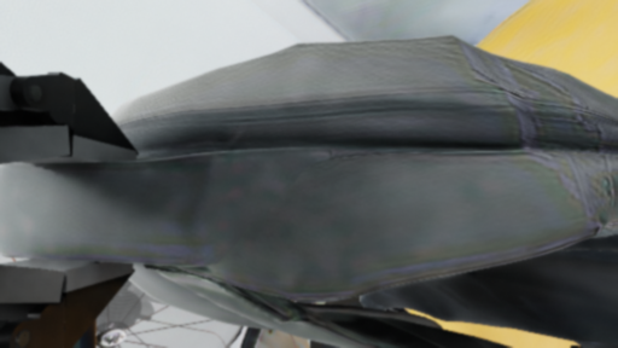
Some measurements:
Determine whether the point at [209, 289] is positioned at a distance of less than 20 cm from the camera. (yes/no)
Yes.
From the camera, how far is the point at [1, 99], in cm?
10.4 cm.
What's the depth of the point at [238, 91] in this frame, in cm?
14.9 cm.
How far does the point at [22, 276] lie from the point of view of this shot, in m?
0.104 m.
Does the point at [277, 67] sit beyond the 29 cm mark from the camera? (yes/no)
No.
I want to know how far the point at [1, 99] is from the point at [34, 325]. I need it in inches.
2.2 in.
